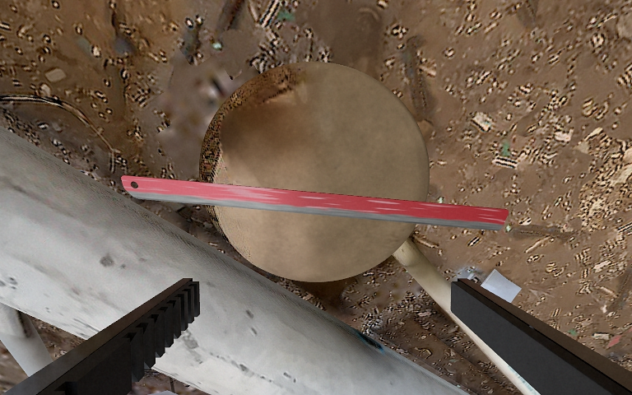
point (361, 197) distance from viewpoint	0.177 m
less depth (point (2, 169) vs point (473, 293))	Point (473, 293)
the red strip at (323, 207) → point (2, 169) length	0.247 m
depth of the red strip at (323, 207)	0.181 m
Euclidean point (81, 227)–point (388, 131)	0.246 m
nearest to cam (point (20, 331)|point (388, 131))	Point (388, 131)
